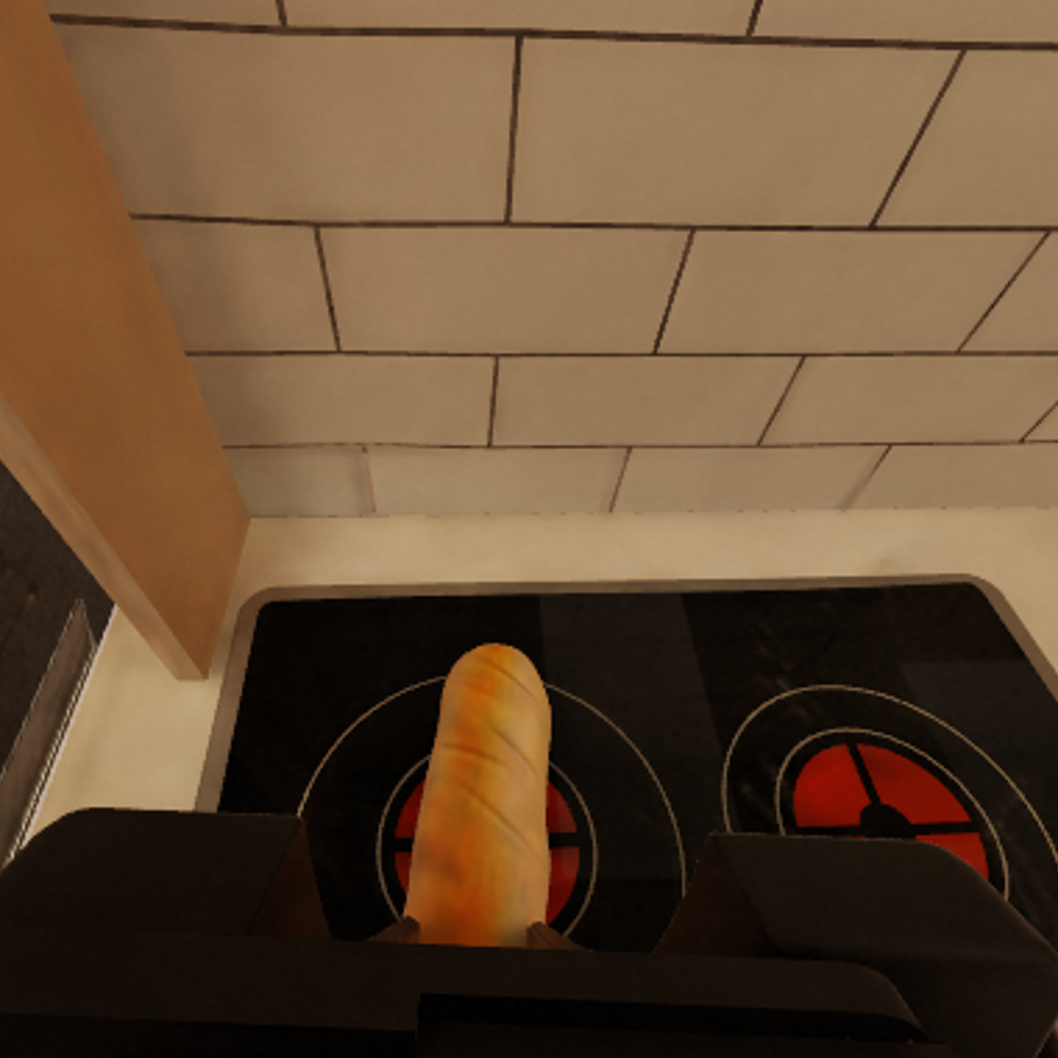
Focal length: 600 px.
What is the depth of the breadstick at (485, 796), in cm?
14.6
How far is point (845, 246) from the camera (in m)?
0.167
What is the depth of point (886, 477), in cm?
23.9
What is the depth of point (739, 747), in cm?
18.6
